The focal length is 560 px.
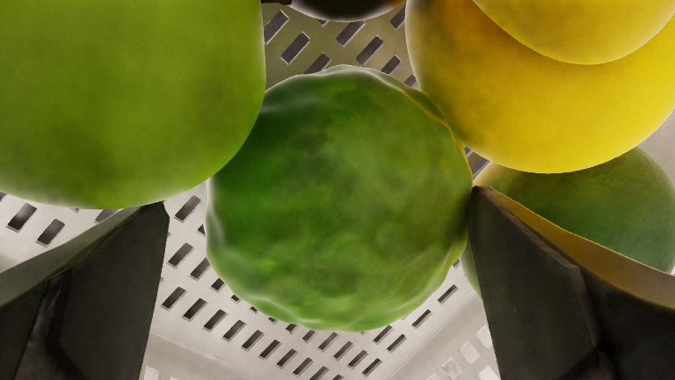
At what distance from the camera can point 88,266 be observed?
0.348 feet

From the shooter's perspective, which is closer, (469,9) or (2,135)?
(2,135)

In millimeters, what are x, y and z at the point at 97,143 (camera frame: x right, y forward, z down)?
(-40, 92, -8)

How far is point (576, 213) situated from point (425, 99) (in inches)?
2.27

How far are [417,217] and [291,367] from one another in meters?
0.127

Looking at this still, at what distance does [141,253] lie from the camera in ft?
0.439

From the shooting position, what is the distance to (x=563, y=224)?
0.541ft

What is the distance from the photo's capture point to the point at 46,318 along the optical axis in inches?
3.59

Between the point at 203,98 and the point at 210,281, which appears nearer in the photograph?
the point at 203,98

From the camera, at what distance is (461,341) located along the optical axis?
0.800 feet

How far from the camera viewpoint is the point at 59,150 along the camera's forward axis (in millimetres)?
91

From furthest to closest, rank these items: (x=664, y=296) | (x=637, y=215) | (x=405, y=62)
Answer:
1. (x=405, y=62)
2. (x=637, y=215)
3. (x=664, y=296)

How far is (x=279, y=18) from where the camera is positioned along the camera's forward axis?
0.572ft

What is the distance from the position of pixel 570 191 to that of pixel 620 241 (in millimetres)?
20

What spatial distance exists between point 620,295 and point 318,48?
0.398 feet

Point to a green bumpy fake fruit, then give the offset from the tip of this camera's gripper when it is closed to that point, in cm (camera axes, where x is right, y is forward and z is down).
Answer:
(381, 194), offset (1.6, -1.6, 0.2)

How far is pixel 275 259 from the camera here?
0.439 feet

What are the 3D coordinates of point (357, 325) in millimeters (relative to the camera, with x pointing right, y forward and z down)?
(5, 149, 36)
